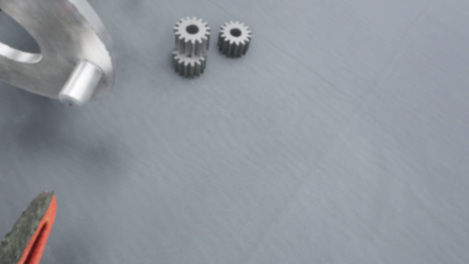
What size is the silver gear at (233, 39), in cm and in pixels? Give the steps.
Actual span ≈ 4.4 cm
Endpoints: (231, 55), (237, 21)
Apparent span = √((237 − 231)² + (55 − 21)²) = 35 px
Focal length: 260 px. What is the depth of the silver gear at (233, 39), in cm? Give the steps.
Distance = focal length × actual span / apparent span = 260 × 4.4 / 35 = 32.7 cm
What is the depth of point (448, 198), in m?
0.294
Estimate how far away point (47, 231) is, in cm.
12.2
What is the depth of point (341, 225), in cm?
26.9
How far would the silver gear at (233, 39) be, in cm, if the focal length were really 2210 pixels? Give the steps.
Distance = focal length × actual span / apparent span = 2210 × 4.4 / 35 = 277.8 cm
